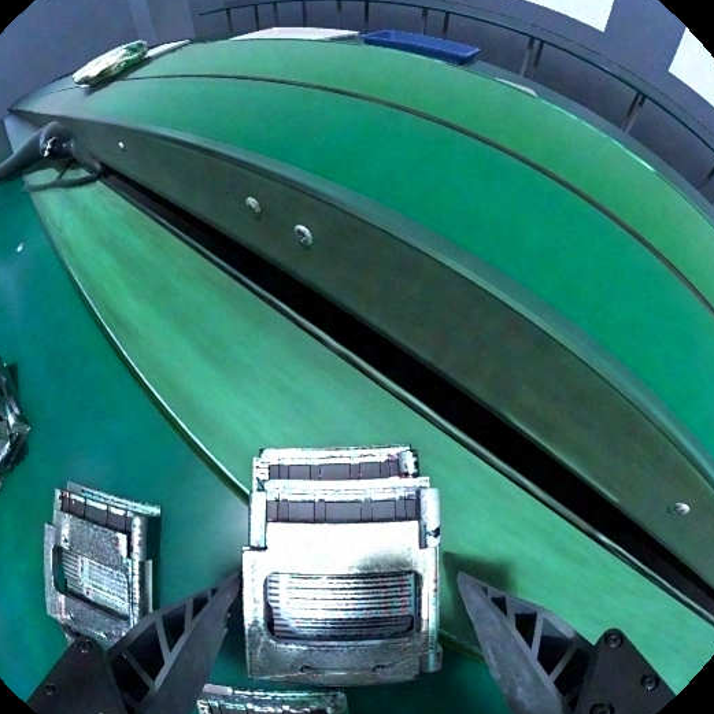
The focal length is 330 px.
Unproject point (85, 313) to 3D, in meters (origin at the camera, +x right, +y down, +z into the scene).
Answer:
(-0.203, -0.033, 0.183)

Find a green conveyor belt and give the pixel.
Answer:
[659, 322]

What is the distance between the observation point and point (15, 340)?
0.563ft

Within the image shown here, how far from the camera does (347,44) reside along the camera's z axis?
23.3cm

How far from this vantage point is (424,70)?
7.44 inches

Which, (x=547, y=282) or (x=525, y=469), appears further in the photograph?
(x=525, y=469)

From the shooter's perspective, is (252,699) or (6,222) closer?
(252,699)

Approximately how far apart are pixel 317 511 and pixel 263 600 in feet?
0.138

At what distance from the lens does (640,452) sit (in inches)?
3.32

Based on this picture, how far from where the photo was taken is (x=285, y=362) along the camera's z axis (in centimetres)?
17.4

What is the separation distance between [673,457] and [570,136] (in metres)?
0.207

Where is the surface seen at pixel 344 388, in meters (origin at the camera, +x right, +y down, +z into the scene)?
(-0.006, 0.016, 0.169)

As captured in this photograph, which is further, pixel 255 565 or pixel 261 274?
pixel 261 274

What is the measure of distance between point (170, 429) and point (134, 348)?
6.4 cm

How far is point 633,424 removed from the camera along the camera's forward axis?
8.0 centimetres

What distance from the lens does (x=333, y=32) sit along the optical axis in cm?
55.5

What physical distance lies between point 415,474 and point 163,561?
5.32 inches

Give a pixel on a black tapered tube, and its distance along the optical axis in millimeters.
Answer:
(66, 147), 244 millimeters

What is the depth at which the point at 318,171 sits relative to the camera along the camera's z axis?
0.112 meters
